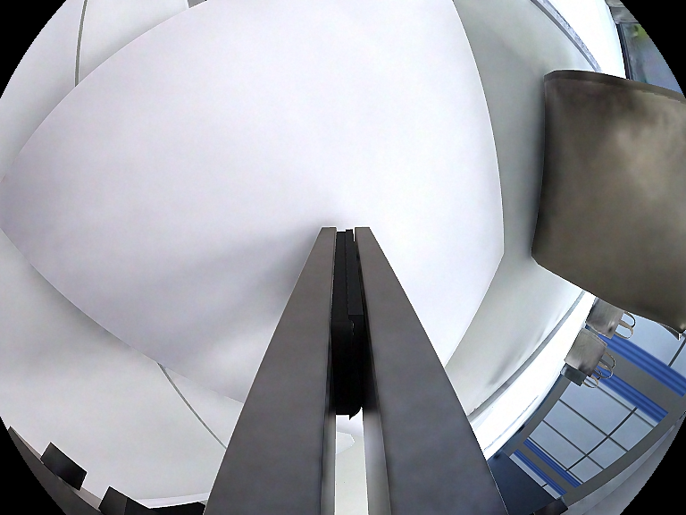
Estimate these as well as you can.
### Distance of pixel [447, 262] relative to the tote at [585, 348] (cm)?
182.0cm.

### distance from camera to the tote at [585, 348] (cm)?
105.6cm.

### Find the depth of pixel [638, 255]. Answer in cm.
11.9cm.

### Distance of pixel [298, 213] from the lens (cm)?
6.7cm.

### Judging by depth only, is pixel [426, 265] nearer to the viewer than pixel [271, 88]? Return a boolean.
False

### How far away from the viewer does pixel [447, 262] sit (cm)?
13.4cm.

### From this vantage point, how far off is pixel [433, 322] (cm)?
14.0cm.

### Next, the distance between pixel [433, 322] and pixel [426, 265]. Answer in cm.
4.2cm.

